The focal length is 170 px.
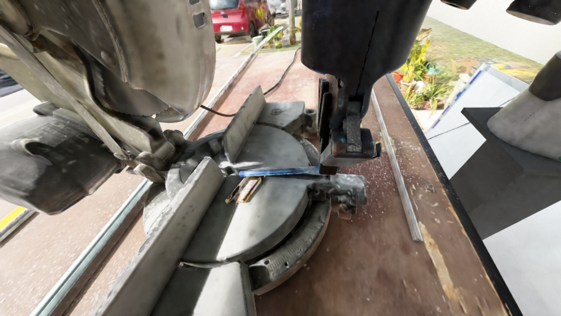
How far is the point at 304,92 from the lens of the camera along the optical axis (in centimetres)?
61.4

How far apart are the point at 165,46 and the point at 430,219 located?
15.31 inches

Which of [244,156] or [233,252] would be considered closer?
[233,252]

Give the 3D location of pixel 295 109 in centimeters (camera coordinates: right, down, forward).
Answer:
(3.3, -10.8, 37.7)

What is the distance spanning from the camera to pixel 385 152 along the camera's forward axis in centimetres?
36.4

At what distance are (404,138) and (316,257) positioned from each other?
329mm

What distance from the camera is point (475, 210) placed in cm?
43.3

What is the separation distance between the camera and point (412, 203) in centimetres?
28.0

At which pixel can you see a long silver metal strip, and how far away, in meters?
[408, 212], 0.261 meters

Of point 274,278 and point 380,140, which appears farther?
point 380,140

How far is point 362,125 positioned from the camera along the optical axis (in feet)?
1.436

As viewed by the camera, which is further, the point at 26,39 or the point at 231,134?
the point at 231,134

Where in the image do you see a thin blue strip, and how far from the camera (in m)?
(310,169), 0.221 m

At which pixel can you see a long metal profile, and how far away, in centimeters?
[51, 308], 23.7 centimeters

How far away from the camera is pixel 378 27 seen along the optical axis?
87 mm

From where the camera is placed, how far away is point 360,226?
26.7 cm

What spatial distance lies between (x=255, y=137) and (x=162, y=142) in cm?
15.0

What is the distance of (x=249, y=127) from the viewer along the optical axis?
338mm

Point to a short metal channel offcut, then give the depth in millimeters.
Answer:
[252, 182], 247 millimeters

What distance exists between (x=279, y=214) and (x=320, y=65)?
16.4 centimetres

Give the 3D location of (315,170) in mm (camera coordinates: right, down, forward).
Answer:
(46, 17, 219)
